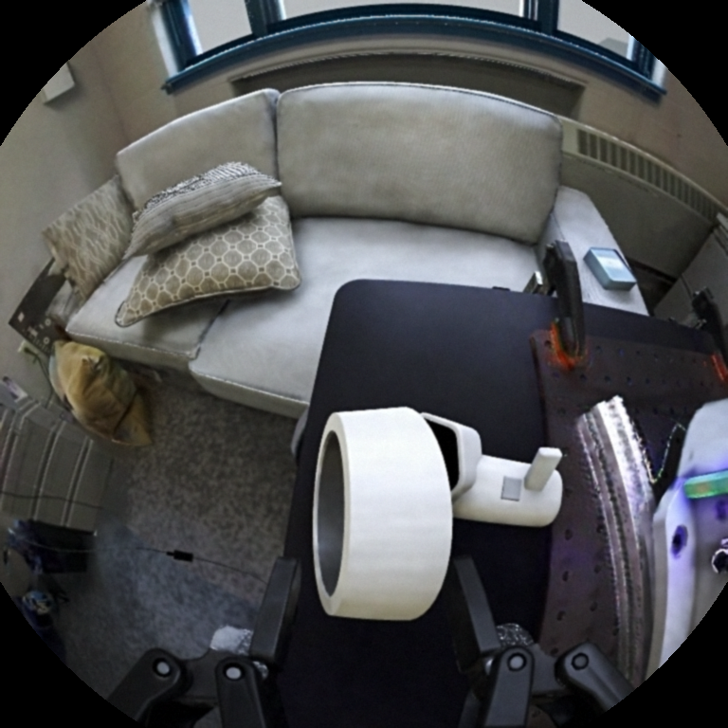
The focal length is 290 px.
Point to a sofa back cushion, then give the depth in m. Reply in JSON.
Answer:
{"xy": [490, 137], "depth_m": 0.593}

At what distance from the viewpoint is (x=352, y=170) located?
2.449ft

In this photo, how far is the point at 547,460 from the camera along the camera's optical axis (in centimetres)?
10.6

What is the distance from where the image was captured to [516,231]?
0.755 metres

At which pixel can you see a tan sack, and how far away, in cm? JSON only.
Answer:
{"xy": [122, 409], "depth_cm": 84.8}

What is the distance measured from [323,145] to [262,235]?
1.265 feet

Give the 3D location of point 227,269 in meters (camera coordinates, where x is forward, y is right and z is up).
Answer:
(0.587, -0.307, 0.213)

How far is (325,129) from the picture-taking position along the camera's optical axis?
2.235ft

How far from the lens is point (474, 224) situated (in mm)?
778

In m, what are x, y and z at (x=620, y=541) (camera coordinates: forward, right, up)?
(0.102, 0.152, -0.105)

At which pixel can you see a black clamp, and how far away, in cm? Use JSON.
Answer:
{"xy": [569, 330], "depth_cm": 16.0}

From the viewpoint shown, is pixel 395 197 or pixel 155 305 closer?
pixel 155 305

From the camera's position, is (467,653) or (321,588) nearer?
(467,653)

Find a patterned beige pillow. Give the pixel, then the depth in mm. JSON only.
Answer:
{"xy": [234, 247], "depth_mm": 596}

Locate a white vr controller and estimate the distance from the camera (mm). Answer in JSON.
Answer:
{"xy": [393, 541], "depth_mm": 68}

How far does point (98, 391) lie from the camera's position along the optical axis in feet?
2.448

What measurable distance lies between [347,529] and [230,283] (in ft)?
2.129

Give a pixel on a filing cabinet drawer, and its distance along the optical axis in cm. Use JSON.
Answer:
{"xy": [79, 479], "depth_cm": 71.1}

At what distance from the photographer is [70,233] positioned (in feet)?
2.211

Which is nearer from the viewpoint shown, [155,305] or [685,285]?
[155,305]

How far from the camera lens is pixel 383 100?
60.4cm

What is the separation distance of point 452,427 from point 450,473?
21mm

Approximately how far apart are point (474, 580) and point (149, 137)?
1.522 meters
